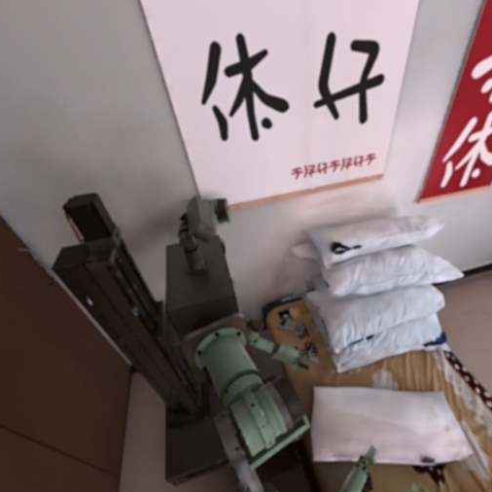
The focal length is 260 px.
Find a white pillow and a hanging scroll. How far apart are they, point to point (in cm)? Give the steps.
White pillow: pixel (359, 240), depth: about 122.2 cm
Hanging scroll: pixel (288, 97), depth: about 95.7 cm
Offset in the image plane: about 61.8 cm
Depth offset = 122.2 - 95.7 = 26.5 cm
Distance = sqrt(offset in the image plane^2 + depth offset^2) = sqrt(61.8^2 + 26.5^2) = 67.2 cm
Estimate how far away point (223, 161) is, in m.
1.03
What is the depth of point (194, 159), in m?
1.00
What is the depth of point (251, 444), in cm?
43.1
